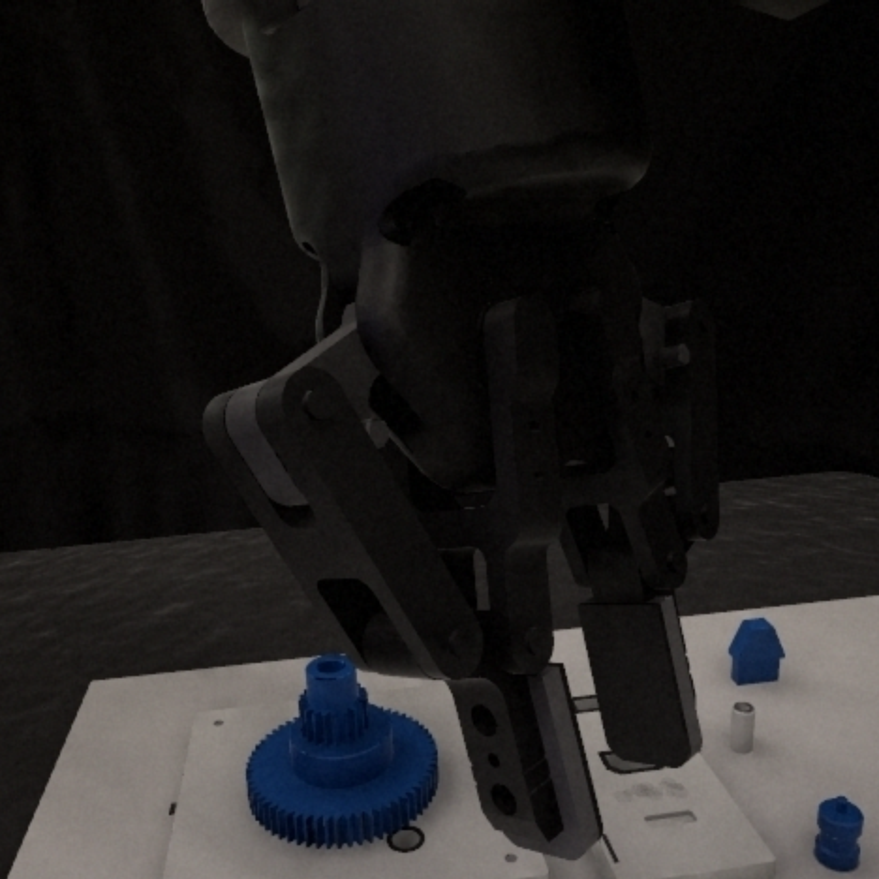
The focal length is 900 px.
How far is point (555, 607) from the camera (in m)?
0.449
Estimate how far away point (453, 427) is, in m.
0.162
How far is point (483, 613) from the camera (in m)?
0.164
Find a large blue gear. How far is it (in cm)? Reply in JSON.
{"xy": [404, 776], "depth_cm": 28.2}
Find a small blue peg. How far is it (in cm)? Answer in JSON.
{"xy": [834, 838], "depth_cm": 26.2}
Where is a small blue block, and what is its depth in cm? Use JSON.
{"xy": [754, 635], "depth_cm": 35.6}
